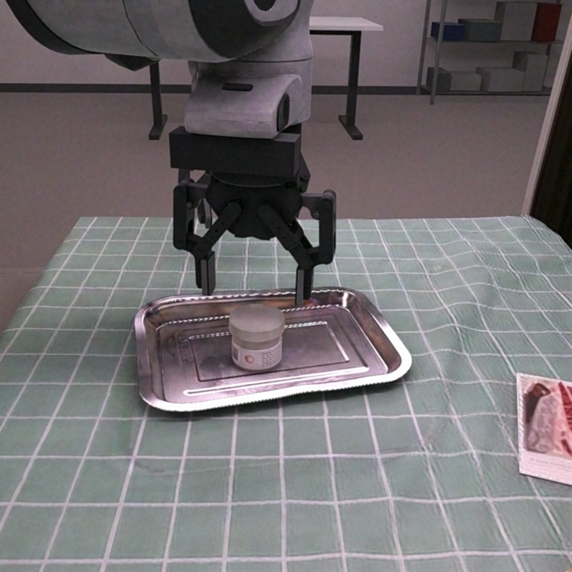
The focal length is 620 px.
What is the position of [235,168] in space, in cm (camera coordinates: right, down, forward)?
(-3.6, -8.3, 43.6)

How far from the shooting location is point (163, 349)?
618 mm

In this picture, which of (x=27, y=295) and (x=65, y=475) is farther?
(x=27, y=295)

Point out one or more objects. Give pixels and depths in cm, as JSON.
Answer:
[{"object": "jar", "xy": [243, 349], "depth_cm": 57.6}]

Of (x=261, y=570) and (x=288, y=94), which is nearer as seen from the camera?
(x=261, y=570)

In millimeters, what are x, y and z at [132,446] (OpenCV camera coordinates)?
(-124, 129, 496)

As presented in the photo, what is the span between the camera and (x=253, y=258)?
32.27 inches

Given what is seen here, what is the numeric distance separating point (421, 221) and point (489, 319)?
29.7cm

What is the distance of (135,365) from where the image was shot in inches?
23.43

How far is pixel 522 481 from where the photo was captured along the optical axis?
470 millimetres

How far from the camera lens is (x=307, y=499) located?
0.449m

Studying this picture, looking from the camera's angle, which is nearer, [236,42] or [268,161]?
[236,42]

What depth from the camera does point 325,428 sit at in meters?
0.520

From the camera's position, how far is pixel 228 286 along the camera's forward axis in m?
0.747

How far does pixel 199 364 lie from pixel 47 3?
33.8cm

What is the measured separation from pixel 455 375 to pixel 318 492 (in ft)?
0.661

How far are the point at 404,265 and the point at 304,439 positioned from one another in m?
0.370

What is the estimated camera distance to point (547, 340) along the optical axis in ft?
2.145
